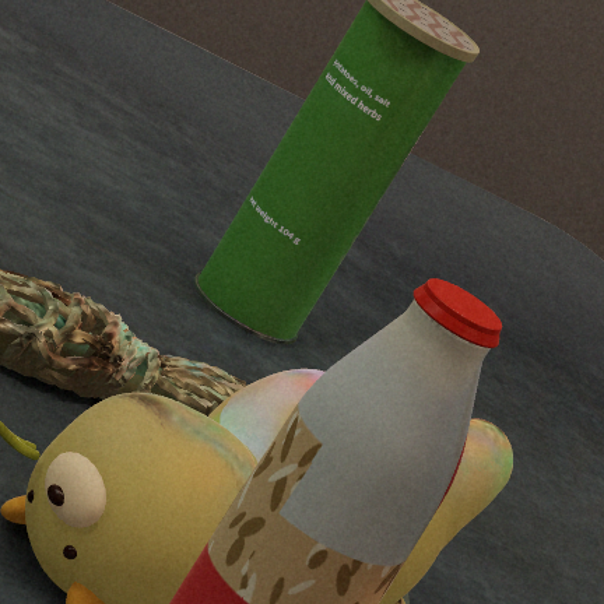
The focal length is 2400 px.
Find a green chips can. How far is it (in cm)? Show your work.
Pixel: (297, 263)
Edges: (235, 325), (413, 36)
Apparent size = √((413 - 235)² + (325 - 36)²) = 339 px
Physical size ≈ 18.7 cm
Distance = focal length · physical size / apparent size = 2400 · 18.7 / 339 = 132.4 cm
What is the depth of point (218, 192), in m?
1.52
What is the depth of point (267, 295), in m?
1.31
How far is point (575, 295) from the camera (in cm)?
178.8
